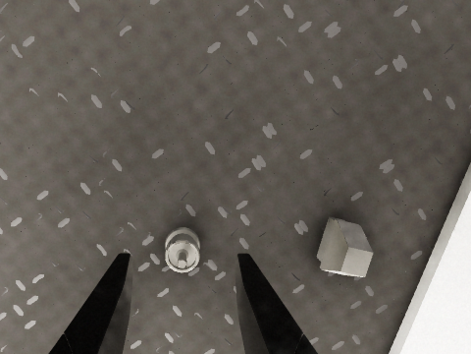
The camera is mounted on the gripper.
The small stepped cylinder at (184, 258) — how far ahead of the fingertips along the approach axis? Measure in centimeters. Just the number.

0.8

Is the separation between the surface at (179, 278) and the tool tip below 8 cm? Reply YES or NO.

YES

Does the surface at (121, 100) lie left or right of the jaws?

left

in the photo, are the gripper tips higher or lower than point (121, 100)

lower

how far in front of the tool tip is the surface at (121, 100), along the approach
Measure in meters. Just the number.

0.052

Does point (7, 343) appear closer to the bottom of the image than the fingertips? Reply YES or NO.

YES

